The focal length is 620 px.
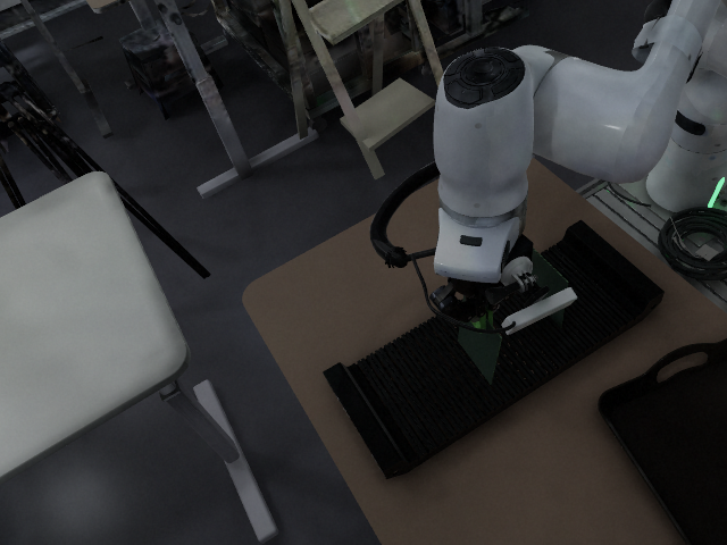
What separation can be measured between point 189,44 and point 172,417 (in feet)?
4.088

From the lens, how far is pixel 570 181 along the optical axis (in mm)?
2300

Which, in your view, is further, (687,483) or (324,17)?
(324,17)

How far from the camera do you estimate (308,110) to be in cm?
259.7

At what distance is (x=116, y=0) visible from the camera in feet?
6.095

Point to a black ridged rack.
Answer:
(595, 275)

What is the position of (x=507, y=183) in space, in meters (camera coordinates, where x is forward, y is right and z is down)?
(0.554, 0.129, -0.080)

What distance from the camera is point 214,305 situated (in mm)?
2243

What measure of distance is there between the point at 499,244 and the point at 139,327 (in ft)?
2.423

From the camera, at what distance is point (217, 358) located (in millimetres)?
2105

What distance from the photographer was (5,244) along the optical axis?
50.68 inches

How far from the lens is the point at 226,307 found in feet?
7.317

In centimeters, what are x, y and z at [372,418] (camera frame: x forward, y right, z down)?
(85.3, 1.2, 20.0)

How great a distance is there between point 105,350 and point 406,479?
1.871ft

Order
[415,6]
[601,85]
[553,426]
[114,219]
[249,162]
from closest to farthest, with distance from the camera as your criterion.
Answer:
[601,85]
[553,426]
[114,219]
[415,6]
[249,162]

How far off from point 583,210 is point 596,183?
0.836 feet

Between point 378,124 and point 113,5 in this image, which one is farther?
point 378,124

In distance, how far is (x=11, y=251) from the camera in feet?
4.170
